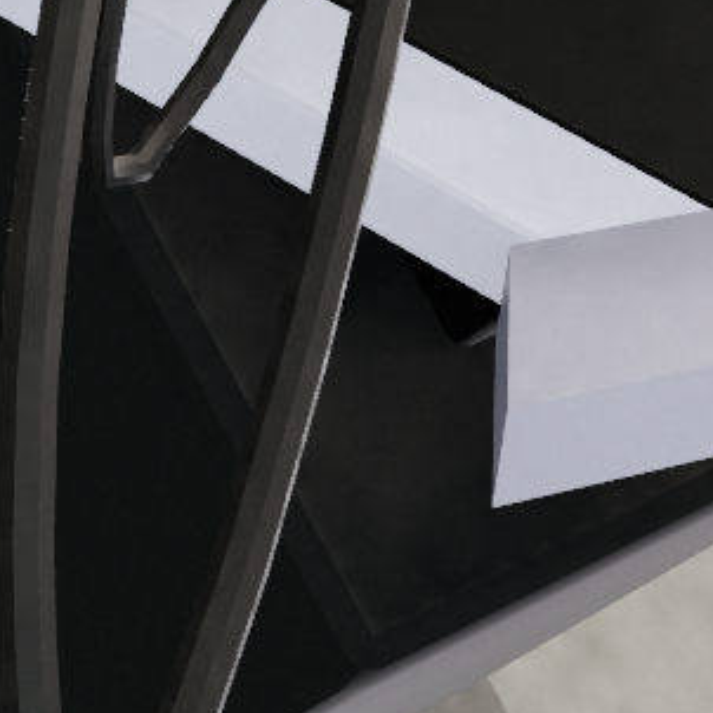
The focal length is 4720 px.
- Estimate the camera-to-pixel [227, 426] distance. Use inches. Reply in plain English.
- 34.2 inches, roughly.
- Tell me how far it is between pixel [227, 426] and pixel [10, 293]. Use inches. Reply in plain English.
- Estimated: 14.1 inches.
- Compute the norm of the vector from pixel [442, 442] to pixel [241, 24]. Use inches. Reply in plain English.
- That's roughly 12.9 inches.
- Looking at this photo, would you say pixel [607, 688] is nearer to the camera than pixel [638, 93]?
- no
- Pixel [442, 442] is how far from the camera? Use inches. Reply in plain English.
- It's roughly 35.1 inches from the lens.
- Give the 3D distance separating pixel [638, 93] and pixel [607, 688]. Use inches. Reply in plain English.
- Close to 32.8 inches.
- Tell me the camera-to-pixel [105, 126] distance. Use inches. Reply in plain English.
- It's about 21.7 inches away.
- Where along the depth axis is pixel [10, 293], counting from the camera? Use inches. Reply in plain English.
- About 20.1 inches.
